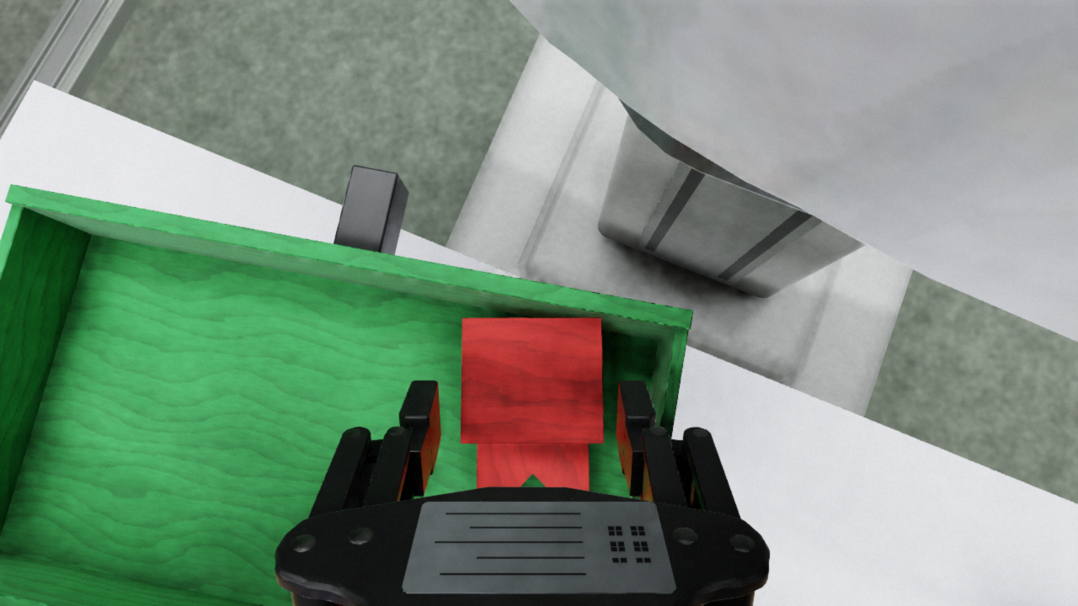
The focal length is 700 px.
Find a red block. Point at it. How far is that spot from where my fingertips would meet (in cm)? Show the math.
Where the fingertips would meet: pixel (528, 412), depth ≈ 19.6 cm
Red block: pixel (505, 360), depth ≈ 21.8 cm
Ahead = object depth - fingertip depth = 21.8 - 19.6 = 2.2 cm
Right of the fingertips ≈ -0.8 cm
Down from the fingertips ≈ -1.3 cm
Distance = sqrt(ahead^2 + right^2 + down^2) = sqrt(2.2^2 + (-0.8)^2 + (-1.3)^2) = 2.7 cm
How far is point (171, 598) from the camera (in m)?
0.225
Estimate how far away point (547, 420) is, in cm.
21.5
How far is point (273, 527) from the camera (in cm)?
23.8
